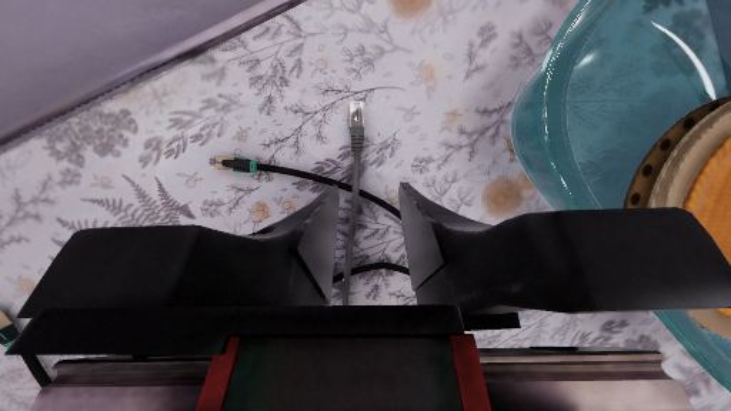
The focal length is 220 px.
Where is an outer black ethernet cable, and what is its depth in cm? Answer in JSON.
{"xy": [269, 169], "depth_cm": 19.5}
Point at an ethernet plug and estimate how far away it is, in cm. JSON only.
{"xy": [242, 167], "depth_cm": 19.1}
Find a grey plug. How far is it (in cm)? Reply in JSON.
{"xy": [359, 123], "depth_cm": 19.3}
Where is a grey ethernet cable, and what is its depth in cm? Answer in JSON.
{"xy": [356, 183], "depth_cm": 19.6}
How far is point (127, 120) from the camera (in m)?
0.192
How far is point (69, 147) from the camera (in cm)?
19.2
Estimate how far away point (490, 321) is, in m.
0.068
